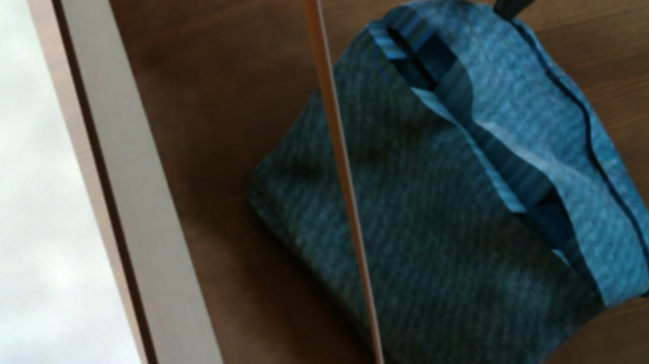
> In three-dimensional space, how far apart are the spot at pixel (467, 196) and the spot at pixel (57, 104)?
They're about 40.5 inches apart.
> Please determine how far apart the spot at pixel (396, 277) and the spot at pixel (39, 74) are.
~39.9 inches
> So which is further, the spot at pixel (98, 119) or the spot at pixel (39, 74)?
The spot at pixel (39, 74), it's more distant.
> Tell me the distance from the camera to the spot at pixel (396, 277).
Depth: 25.8 inches.
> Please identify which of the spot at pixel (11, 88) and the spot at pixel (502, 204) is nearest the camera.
The spot at pixel (502, 204), by the look of it.
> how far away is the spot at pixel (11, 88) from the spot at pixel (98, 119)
Roughly 54.9 inches in a straight line.
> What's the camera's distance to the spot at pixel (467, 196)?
Somewhere near 24.3 inches.
